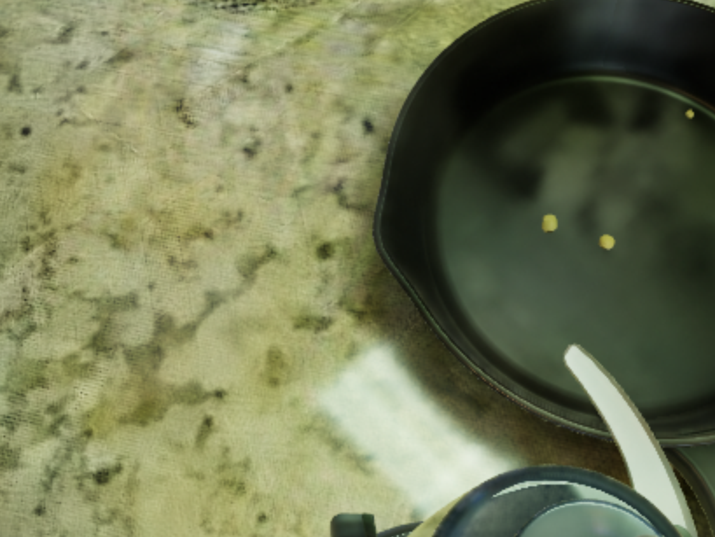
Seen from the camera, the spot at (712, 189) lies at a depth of 38 cm.
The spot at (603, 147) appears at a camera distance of 38 cm.
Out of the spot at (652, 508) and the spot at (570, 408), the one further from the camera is the spot at (570, 408).
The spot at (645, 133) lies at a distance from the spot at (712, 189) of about 3 cm.
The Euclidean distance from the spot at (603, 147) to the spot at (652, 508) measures 27 cm.
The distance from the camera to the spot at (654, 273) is 37 cm.
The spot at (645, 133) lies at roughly 39 cm from the camera.
